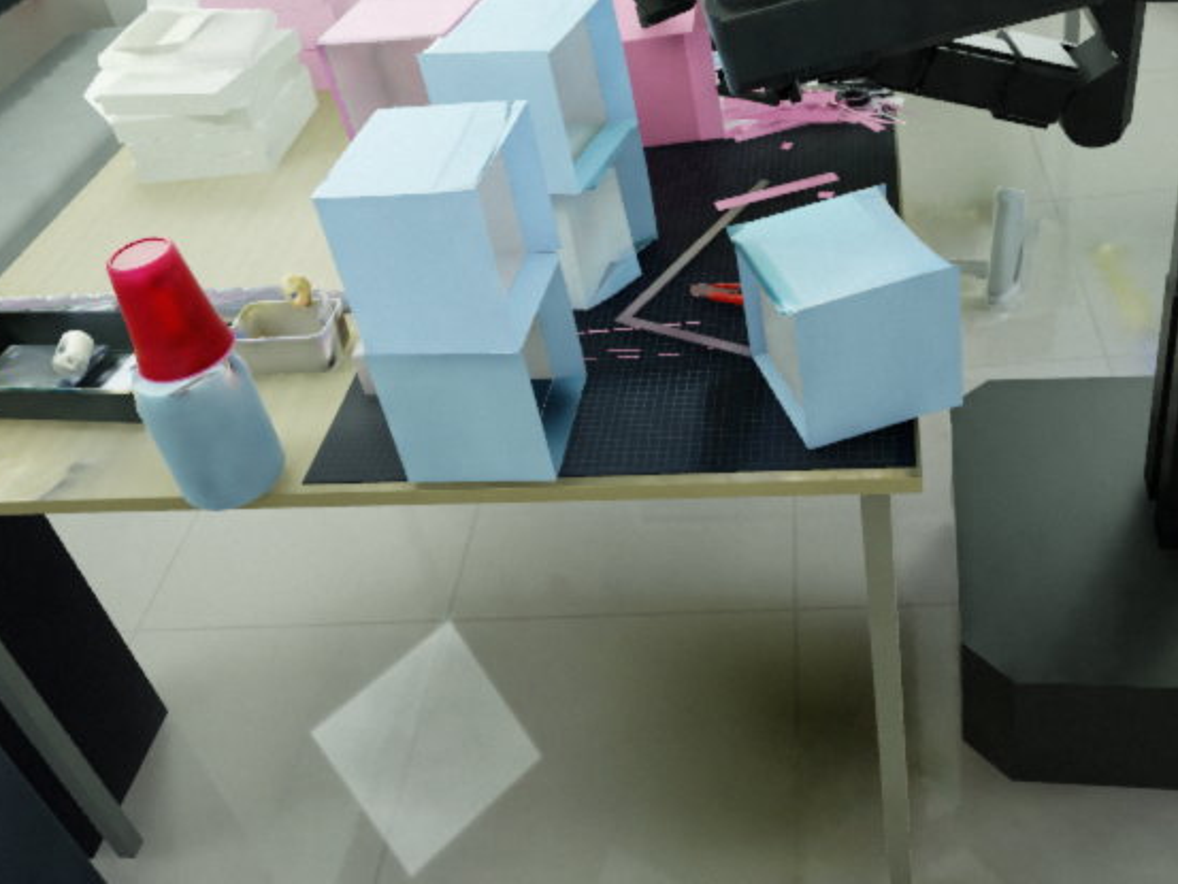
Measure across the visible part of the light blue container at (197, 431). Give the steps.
Real size ≈ 10.7 cm
Edges: (157, 451), (264, 404)
Size in pixels = √((264 − 157)² + (451 − 404)²) = 117 px
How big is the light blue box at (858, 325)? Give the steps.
Real size ≈ 21.8 cm
Edges: (824, 200), (886, 425)
Size in pixels = √((886 − 824)² + (425 − 200)²) = 233 px
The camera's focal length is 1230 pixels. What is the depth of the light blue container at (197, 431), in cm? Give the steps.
Distance from the camera = focal length × real size / size in pixels = 1230 × 10.7 / 117 = 112.5 cm
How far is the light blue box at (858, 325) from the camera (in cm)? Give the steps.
Distance from the camera = focal length × real size / size in pixels = 1230 × 21.8 / 233 = 115.1 cm
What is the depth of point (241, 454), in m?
1.181
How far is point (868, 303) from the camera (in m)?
1.044
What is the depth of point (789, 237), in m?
1.123
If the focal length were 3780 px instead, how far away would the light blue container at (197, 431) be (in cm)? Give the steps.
Distance from the camera = focal length × real size / size in pixels = 3780 × 10.7 / 117 = 345.7 cm
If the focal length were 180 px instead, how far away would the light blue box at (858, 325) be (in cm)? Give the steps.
Distance from the camera = focal length × real size / size in pixels = 180 × 21.8 / 233 = 16.8 cm
